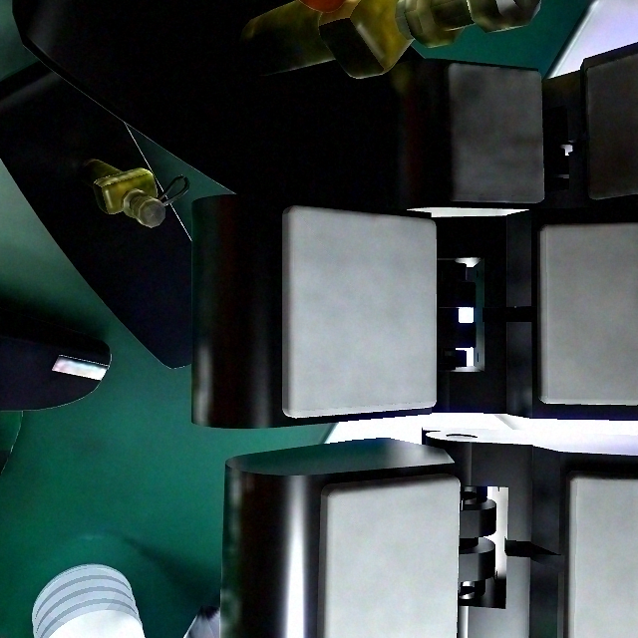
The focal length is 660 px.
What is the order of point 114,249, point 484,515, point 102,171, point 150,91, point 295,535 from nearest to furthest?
point 295,535 < point 484,515 < point 150,91 < point 102,171 < point 114,249

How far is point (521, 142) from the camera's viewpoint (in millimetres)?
129

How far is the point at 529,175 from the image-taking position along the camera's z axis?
5.09 inches

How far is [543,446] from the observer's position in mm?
97

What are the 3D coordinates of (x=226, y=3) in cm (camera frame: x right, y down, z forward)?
(-2.1, -7.3, 15.2)

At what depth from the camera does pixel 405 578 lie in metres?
0.081

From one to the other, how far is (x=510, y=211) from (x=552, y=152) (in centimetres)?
2.2

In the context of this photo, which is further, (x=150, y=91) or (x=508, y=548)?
(x=150, y=91)

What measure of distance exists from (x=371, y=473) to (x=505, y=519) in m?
0.030

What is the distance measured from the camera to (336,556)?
76 millimetres

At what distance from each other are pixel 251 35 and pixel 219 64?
1.1cm

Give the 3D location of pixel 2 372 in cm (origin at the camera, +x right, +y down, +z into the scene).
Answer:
(-17.0, 2.9, 35.3)

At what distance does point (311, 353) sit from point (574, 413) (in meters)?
0.042

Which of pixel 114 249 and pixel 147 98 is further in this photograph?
pixel 114 249

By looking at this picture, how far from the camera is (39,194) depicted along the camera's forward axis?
1.049 feet

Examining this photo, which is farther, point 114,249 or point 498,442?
point 114,249

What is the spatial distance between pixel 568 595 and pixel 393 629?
0.088ft

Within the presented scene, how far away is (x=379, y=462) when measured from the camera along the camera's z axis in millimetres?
87

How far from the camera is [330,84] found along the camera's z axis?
0.176m

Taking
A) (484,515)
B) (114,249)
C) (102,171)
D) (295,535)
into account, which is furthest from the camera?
(114,249)

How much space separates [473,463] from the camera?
0.099 meters

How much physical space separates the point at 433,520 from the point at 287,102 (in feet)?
0.403

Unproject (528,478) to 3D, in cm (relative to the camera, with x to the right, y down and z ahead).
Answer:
(3.1, 2.4, 9.8)
